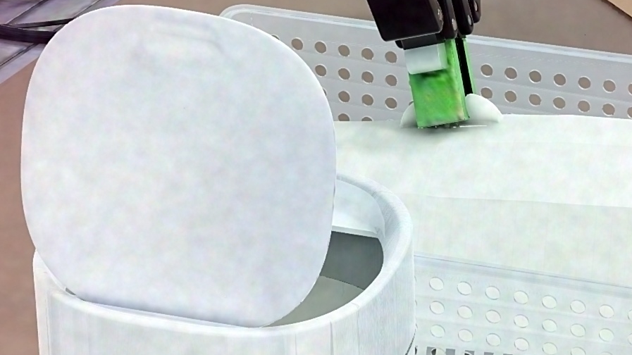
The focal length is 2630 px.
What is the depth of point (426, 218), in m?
1.153
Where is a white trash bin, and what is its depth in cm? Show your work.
Location: (148, 147)
Edges: (33, 269), (414, 269)
Span in the image = 414 - 33 = 381 px
Physical span: about 13.7 cm
Distance from the camera = focal length * physical span / span in the image = 2630 * 13.7 / 381 = 94.6 cm
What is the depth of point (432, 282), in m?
1.151
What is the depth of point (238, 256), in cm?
90.4
